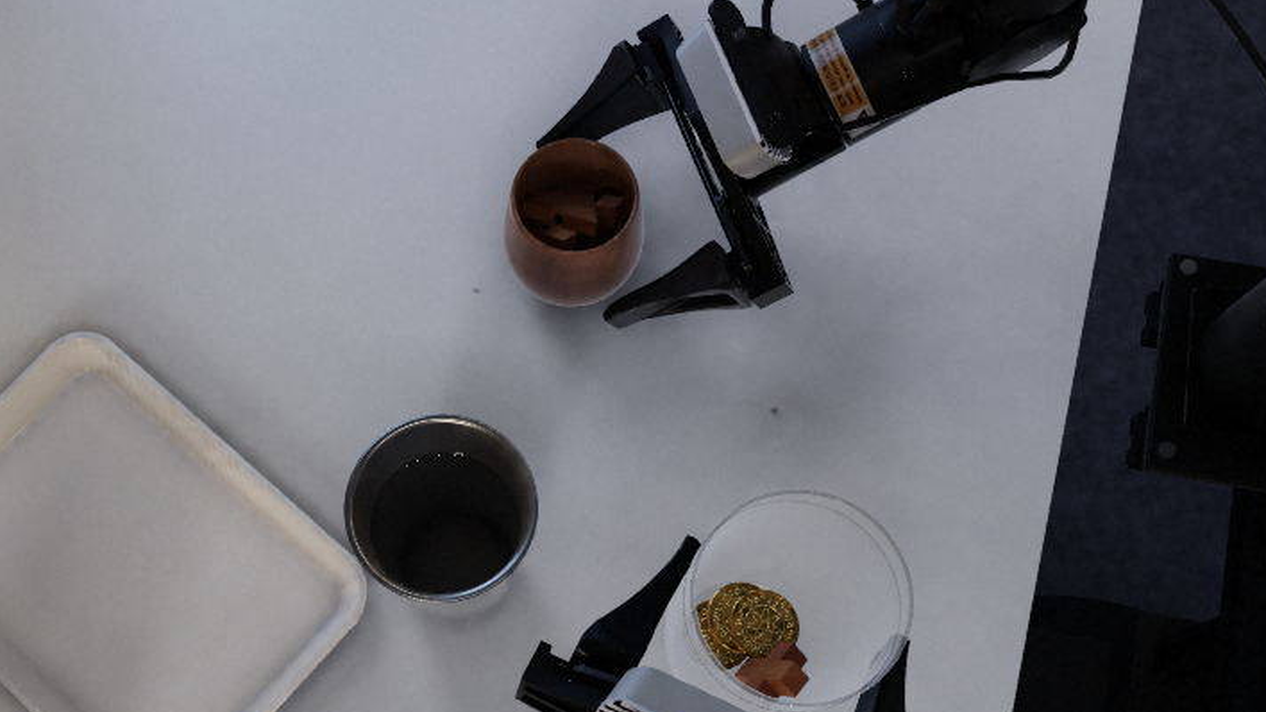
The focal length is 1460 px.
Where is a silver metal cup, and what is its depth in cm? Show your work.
Location: (460, 548)
Edges: (357, 463), (525, 555)
Apparent span = sqrt((525 - 357)^2 + (555 - 463)^2) = 192 px
Actual span ≈ 9.0 cm
Depth = focal length * actual span / apparent span = 1460 * 9.0 / 192 = 68.4 cm
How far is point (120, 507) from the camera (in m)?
0.814
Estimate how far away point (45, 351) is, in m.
0.821
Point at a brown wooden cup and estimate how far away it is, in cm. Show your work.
Location: (562, 156)
Edges: (573, 137), (573, 305)
Apparent span = 305 - 137 = 168 px
Actual span ≈ 8.8 cm
Depth = focal length * actual span / apparent span = 1460 * 8.8 / 168 = 76.5 cm
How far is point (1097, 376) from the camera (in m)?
1.534
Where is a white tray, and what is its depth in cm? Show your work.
Location: (97, 612)
Edges: (8, 688), (236, 452)
Apparent span = sqrt((236 - 8)^2 + (688 - 452)^2) = 328 px
Actual span ≈ 17.5 cm
Depth = focal length * actual span / apparent span = 1460 * 17.5 / 328 = 77.9 cm
